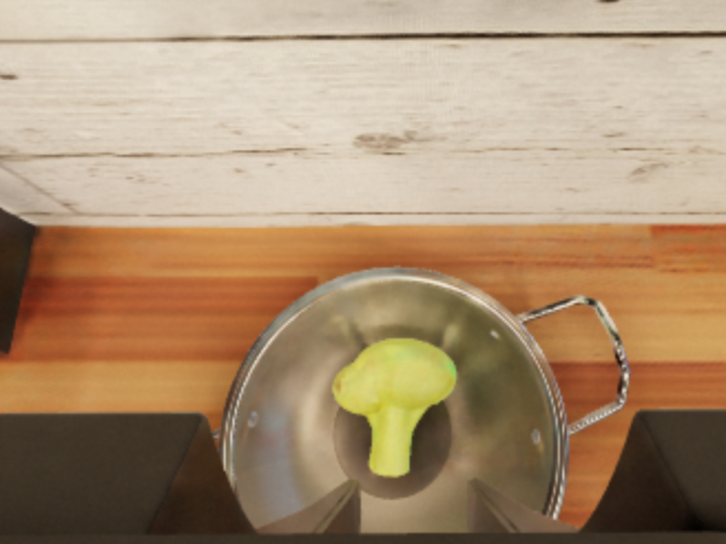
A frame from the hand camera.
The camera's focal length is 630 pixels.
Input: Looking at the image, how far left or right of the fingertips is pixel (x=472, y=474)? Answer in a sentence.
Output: I need to move sideways to line up with pixel (x=472, y=474), and the move is 0.7 in right.
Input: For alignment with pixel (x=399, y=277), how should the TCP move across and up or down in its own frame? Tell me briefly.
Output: It's 0.2 in left and 1.0 in up.
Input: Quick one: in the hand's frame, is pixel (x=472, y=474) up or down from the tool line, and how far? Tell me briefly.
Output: Move 1.3 in down.
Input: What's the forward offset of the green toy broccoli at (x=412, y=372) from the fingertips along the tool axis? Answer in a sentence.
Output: The green toy broccoli at (x=412, y=372) lies ahead of the gripper tips, along the gripper axis, by 1.5 in.
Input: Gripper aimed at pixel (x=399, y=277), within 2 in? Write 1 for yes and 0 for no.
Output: 1
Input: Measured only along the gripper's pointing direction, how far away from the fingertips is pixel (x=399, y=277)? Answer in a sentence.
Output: Ignoring sideways offset, pixel (x=399, y=277) is ahead of the fingertips along the gripper's pointing direction by 2.1 in.
